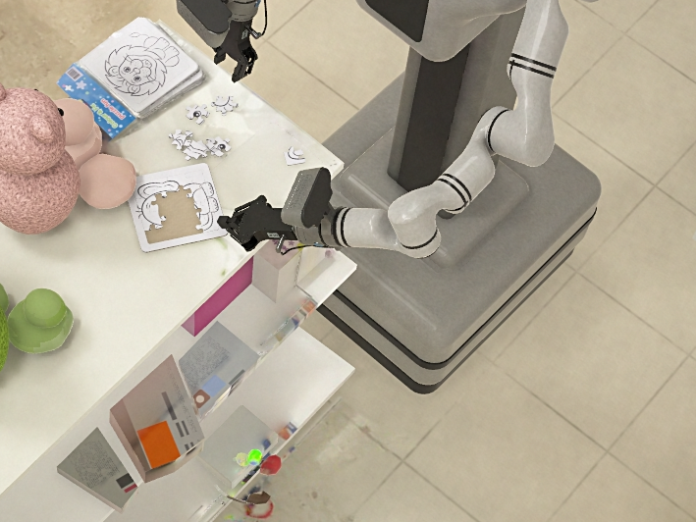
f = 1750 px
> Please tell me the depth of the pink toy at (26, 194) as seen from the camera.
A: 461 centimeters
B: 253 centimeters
B
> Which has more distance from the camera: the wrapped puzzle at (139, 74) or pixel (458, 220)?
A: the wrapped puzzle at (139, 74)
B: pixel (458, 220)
B
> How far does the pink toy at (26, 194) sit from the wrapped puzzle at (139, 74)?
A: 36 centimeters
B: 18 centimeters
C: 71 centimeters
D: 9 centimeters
A
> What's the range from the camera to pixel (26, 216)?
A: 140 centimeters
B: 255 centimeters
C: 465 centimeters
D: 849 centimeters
B
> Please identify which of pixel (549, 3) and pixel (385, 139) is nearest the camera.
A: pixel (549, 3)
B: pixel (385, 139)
A
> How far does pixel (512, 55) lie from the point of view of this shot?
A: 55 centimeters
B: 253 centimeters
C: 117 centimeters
B
